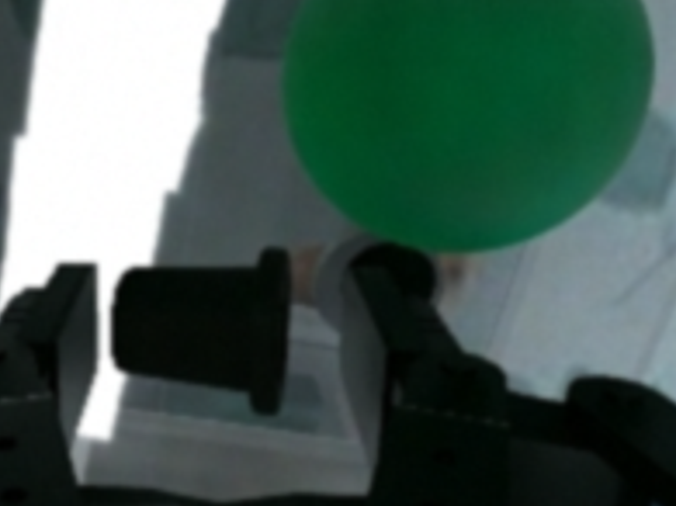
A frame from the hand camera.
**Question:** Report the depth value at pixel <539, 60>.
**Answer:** 0.10 metres

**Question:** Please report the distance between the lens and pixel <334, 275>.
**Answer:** 0.16 metres

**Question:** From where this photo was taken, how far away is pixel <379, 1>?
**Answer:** 0.11 metres

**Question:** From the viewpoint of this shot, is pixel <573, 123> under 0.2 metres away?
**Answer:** yes

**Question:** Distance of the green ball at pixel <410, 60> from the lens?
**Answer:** 0.10 metres

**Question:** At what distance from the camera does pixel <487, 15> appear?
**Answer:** 0.10 metres

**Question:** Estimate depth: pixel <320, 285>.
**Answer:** 0.16 metres

